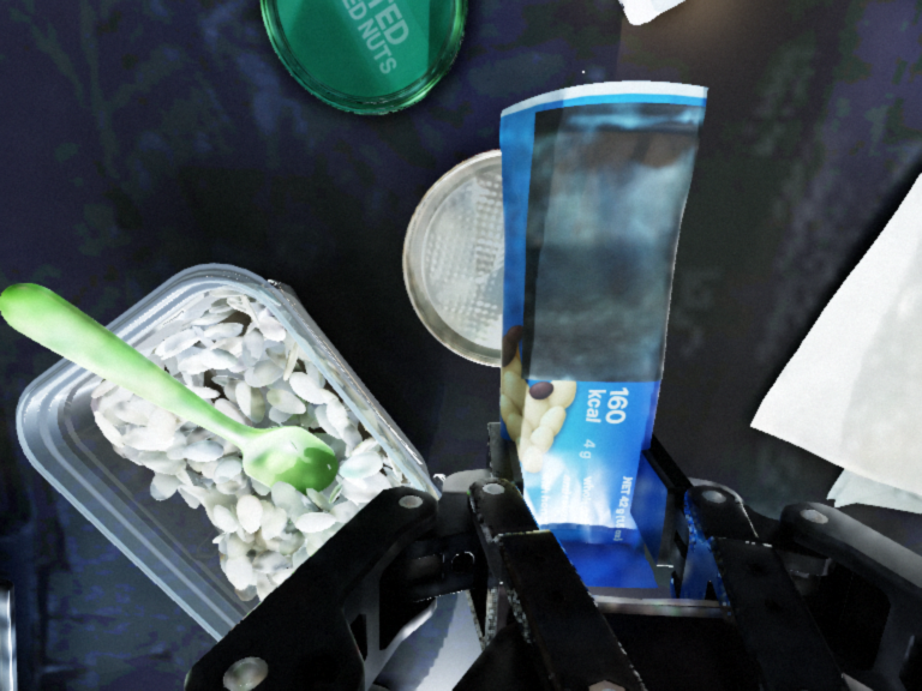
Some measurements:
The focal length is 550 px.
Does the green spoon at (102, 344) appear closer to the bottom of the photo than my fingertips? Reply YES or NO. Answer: NO
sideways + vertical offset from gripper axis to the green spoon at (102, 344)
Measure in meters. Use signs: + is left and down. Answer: 0.173, -0.020
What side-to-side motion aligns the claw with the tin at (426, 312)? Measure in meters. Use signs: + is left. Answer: 0.047
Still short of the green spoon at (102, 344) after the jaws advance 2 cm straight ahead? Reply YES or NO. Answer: YES
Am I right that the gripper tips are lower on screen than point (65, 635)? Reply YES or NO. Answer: NO
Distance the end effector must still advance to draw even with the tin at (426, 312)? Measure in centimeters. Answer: 6.4
